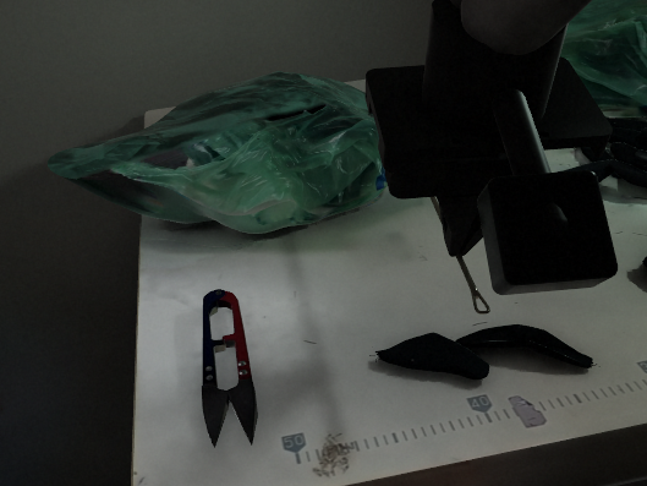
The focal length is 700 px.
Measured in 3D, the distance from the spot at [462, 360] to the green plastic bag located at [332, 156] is 19.2 centimeters.
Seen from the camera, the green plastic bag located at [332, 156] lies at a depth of 51.2 centimeters.
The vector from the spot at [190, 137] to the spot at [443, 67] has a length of 26.4 centimeters.
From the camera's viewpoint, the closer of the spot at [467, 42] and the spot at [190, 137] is the spot at [467, 42].
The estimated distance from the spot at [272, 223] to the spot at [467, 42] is 25.2 centimeters.
